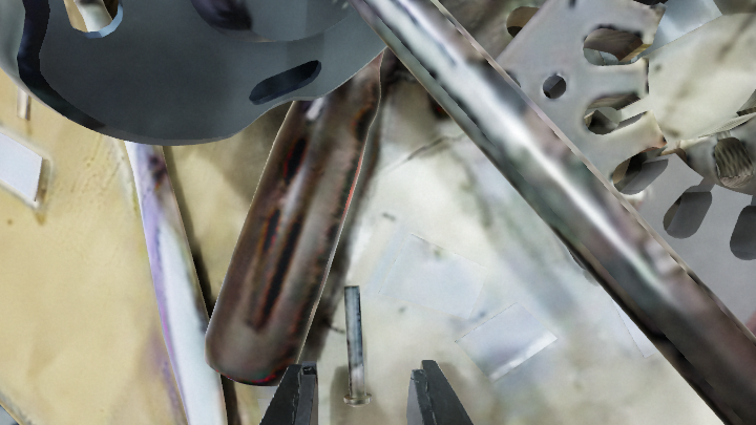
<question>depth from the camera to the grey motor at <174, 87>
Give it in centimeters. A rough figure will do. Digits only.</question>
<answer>8</answer>
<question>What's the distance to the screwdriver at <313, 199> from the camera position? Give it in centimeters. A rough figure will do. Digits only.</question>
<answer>11</answer>
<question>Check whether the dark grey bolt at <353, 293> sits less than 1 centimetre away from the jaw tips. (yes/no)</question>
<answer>no</answer>
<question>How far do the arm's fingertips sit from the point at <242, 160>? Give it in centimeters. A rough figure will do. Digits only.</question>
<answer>6</answer>
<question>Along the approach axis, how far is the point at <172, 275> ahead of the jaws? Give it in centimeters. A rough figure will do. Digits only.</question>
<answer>3</answer>
